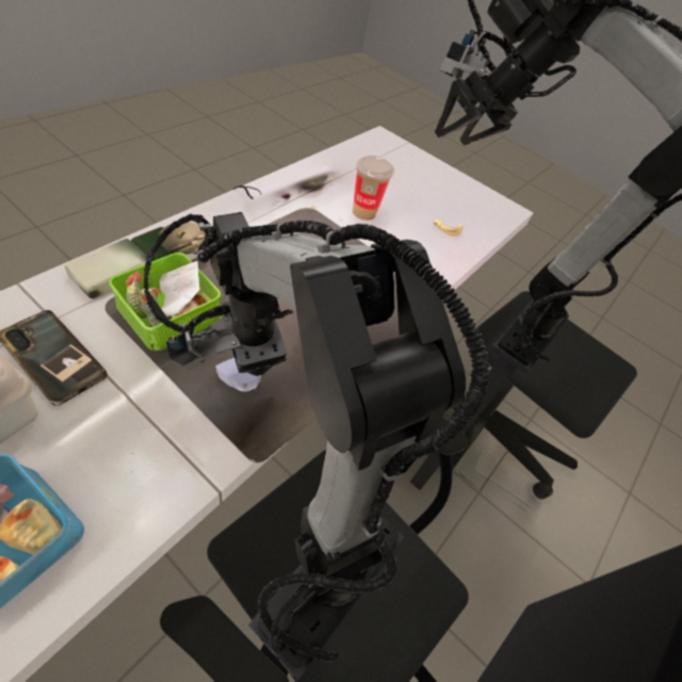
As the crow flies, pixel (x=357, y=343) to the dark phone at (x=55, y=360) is 62.2 centimeters.
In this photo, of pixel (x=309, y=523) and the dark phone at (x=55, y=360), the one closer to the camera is pixel (x=309, y=523).
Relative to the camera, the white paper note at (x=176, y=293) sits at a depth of 82.6 centimeters.
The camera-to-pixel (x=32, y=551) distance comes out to 53.1 centimeters.
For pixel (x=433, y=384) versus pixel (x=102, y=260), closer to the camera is pixel (x=433, y=384).
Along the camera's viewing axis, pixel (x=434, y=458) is 136.7 centimeters out.
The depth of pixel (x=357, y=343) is 28.4 centimeters.
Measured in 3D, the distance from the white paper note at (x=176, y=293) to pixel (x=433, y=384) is 64.1 centimeters.
